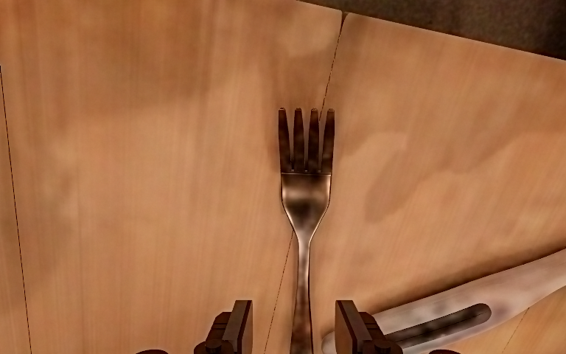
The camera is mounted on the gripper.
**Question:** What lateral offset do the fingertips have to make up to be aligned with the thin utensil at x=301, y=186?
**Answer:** right by 0.005 meters

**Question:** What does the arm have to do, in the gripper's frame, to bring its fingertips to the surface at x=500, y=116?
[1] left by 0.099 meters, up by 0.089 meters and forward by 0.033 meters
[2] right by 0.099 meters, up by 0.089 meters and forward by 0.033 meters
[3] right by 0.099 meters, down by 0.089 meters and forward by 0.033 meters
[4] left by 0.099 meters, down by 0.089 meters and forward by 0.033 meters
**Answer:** 2

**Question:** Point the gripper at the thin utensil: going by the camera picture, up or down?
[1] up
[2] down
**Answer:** 1

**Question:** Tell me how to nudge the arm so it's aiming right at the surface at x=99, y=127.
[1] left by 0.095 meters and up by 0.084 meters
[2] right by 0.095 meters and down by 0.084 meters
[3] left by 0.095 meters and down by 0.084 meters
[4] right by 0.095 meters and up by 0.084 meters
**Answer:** 1

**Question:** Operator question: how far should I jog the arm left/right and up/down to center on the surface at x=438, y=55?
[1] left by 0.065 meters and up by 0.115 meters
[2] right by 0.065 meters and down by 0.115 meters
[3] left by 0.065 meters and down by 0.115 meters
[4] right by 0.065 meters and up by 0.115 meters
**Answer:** 4

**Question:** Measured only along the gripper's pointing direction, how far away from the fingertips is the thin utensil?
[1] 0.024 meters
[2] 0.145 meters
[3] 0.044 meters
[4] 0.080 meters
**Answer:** 3

